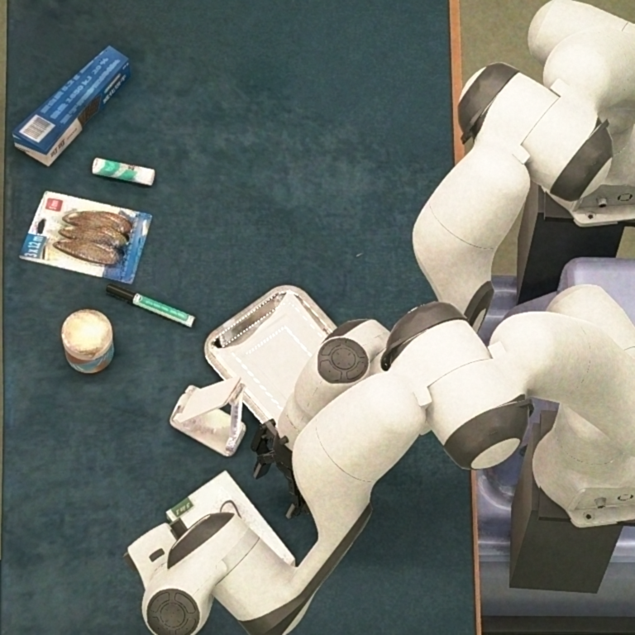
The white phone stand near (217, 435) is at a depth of 11 ft.
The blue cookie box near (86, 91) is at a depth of 12 ft.
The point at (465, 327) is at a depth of 9 ft.
